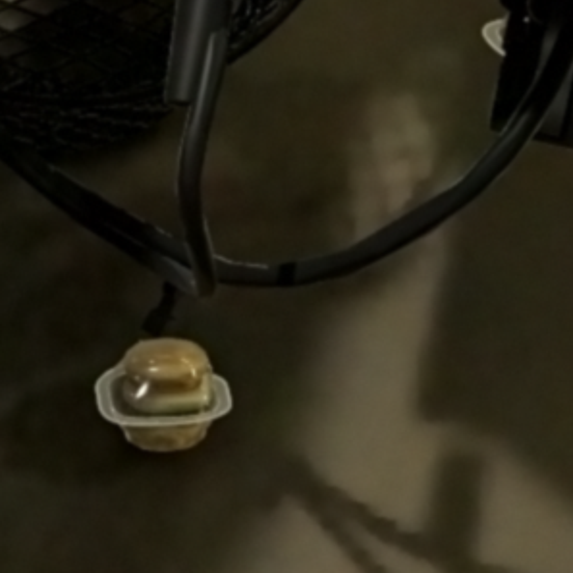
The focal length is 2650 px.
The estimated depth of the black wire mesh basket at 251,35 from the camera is 0.70 m.
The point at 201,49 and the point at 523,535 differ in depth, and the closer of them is the point at 201,49.
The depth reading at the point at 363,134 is 0.81 m.
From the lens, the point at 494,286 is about 0.79 m away.
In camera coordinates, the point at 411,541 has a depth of 0.77 m.
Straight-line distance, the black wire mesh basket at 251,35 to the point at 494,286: 0.14 m.
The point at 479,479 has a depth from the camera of 0.78 m.
